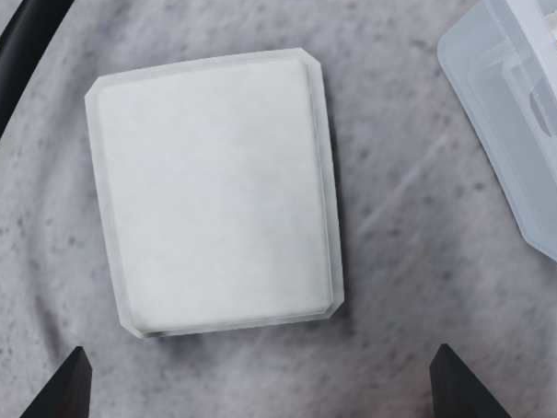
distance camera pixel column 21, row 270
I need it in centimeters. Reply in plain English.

Measured from the camera, pixel column 21, row 270 is 15.0 cm away.

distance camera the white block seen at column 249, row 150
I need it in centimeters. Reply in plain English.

Measured from the camera, the white block seen at column 249, row 150 is 12.5 cm away.

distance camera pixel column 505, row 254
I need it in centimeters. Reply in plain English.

Measured from the camera, pixel column 505, row 254 is 16.1 cm away.

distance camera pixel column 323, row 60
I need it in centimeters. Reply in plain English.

Measured from the camera, pixel column 323, row 60 is 15.0 cm away.

